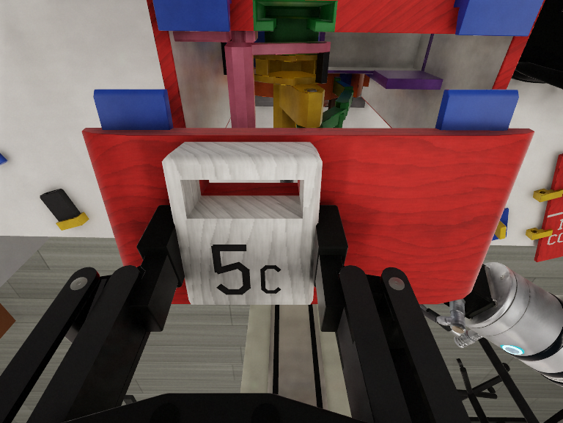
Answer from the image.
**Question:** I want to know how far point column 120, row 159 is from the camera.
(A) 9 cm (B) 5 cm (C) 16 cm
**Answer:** A

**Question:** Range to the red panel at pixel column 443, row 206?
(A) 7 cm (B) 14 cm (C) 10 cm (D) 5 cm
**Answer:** C

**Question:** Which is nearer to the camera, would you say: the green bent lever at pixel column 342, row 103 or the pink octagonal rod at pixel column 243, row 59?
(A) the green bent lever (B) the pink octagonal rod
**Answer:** B

